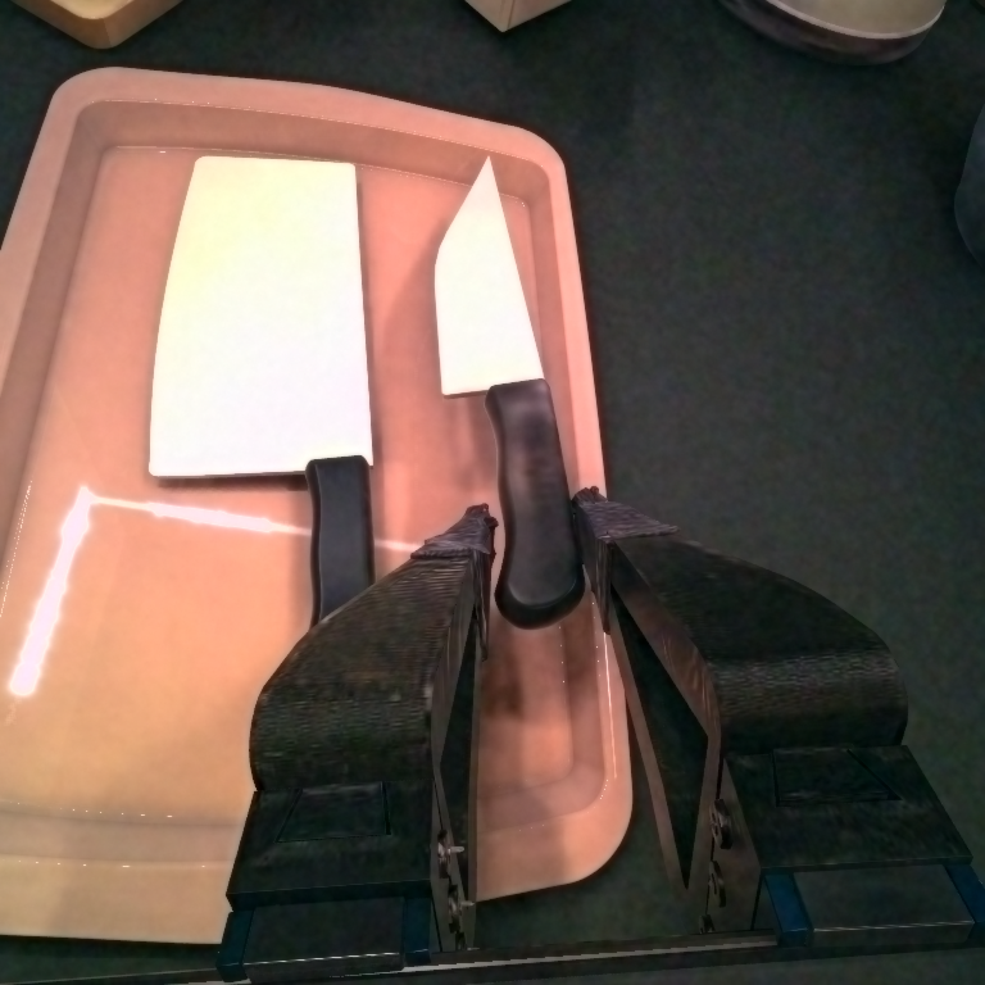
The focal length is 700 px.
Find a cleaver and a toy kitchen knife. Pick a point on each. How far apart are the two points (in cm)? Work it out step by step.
Cleaver: at (282, 250), depth ≈ 19.6 cm
Toy kitchen knife: at (484, 364), depth ≈ 16.3 cm
Gap in the image plane ≈ 6.9 cm
Depth gap = 19.6 − 16.3 = 3.3 cm
Distance = √(gap in the image plane² + depth gap²) = √(6.9² + 3.3²) = 7.6 cm
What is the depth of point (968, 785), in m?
0.182
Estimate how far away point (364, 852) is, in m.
0.068
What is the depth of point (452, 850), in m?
0.076
